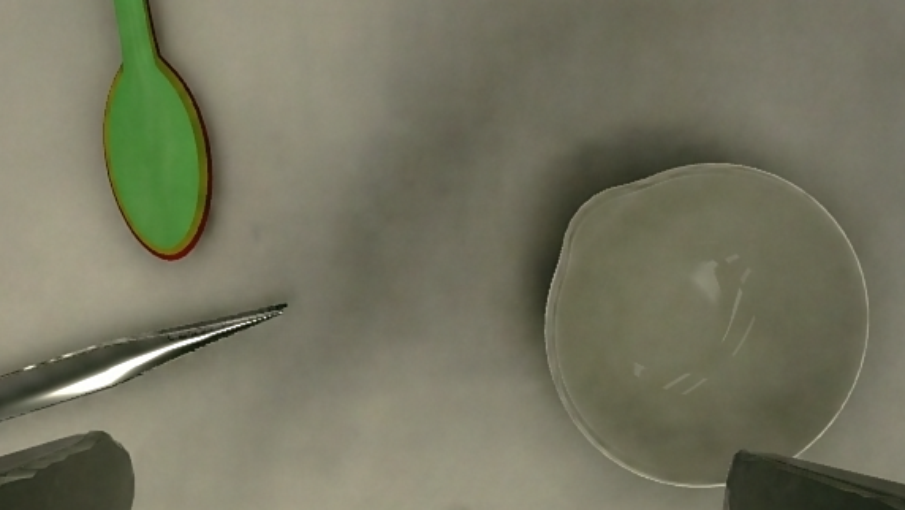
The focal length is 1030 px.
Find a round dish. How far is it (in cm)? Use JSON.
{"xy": [747, 303], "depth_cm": 22.8}
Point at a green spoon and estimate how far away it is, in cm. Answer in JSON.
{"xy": [160, 154], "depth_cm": 21.8}
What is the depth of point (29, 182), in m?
0.222
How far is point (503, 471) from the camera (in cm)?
23.4
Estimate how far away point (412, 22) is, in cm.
22.2
